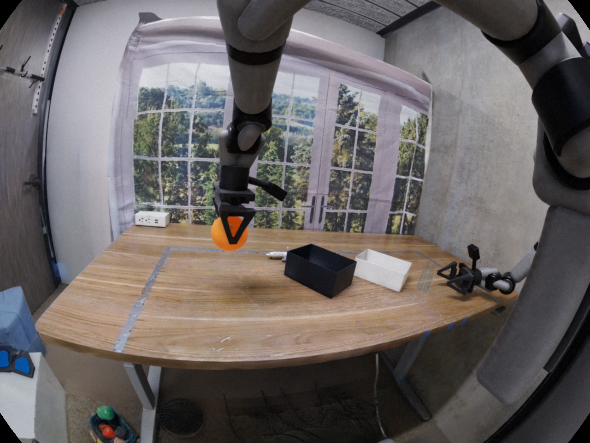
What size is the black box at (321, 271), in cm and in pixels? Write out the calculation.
Actual span ≈ 19.6 cm
Edges: (286, 257), (351, 283)
Span in the image = √((351 - 286)² + (283 - 257)²) = 70 px
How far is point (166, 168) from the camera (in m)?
0.88
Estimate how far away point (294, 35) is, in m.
0.82
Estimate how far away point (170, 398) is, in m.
0.90
